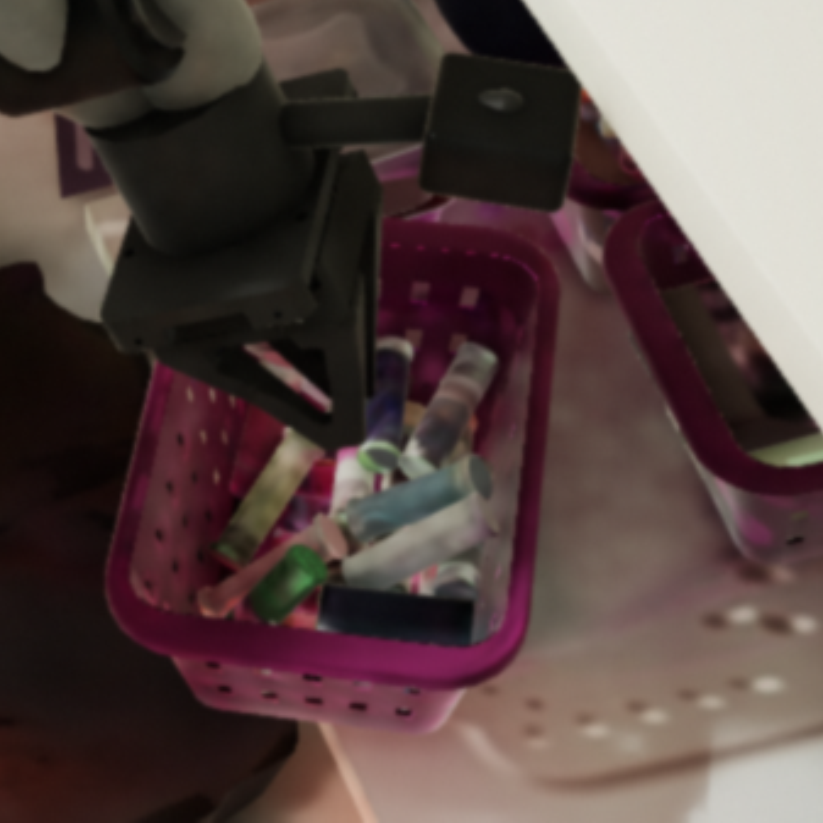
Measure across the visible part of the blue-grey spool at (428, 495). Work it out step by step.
Physical span ~ 5.3 cm
Edges: (347, 525), (488, 473)
Apparent span = sqrt((488 - 347)**2 + (525 - 473)**2) = 150 px
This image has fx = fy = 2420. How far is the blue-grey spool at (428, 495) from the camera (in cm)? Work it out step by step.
Distance = focal length * physical span / apparent span = 2420 * 5.3 / 150 = 85.5 cm
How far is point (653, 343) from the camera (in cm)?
83.3
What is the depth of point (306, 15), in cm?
94.0
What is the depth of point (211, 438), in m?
0.876
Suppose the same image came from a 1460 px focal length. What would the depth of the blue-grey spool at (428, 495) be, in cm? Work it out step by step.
Distance = focal length * physical span / apparent span = 1460 * 5.3 / 150 = 51.6 cm
